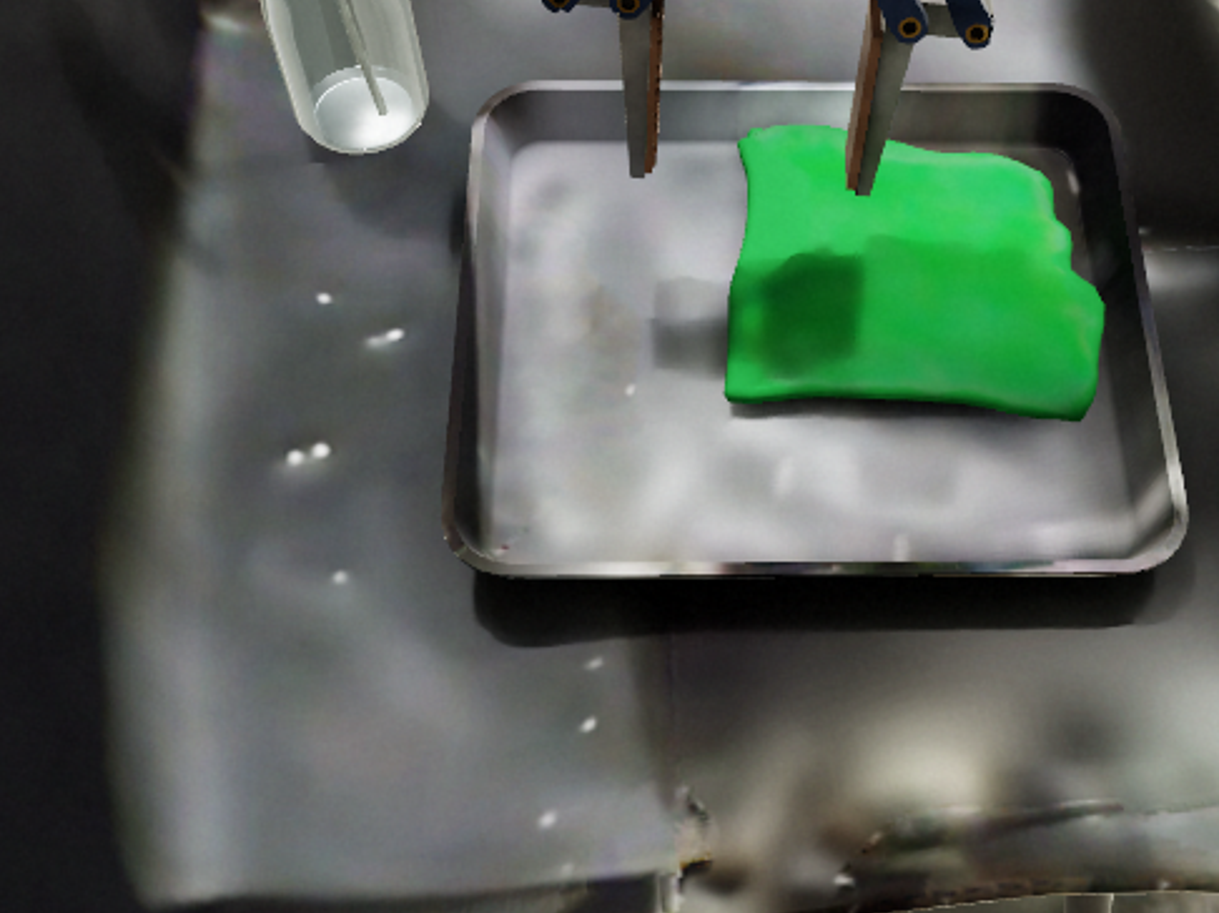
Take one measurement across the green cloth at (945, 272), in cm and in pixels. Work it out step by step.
True span ≈ 11.4 cm
Edges: (737, 262), (1088, 280)
Span in pixels = sqrt((1088 - 737)^2 + (280 - 262)^2) = 351 px
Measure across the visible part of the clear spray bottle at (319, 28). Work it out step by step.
True span ≈ 4.7 cm
Edges: (270, 38), (411, 10)
Span in pixels = sqrt((411 - 270)^2 + (38 - 10)^2) = 144 px
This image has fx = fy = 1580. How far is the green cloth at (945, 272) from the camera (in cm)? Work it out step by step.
Depth = focal length * true span / span in pixels = 1580 * 11.4 / 351 = 51.3 cm
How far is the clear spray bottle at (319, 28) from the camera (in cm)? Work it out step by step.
Depth = focal length * true span / span in pixels = 1580 * 4.7 / 144 = 51.6 cm
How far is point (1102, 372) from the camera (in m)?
0.509
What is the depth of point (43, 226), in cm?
45.3
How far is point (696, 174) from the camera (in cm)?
54.5
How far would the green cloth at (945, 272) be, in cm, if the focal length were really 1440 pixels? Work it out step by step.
Depth = focal length * true span / span in pixels = 1440 * 11.4 / 351 = 46.8 cm
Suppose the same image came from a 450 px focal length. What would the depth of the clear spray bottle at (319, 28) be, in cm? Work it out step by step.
Depth = focal length * true span / span in pixels = 450 * 4.7 / 144 = 14.7 cm
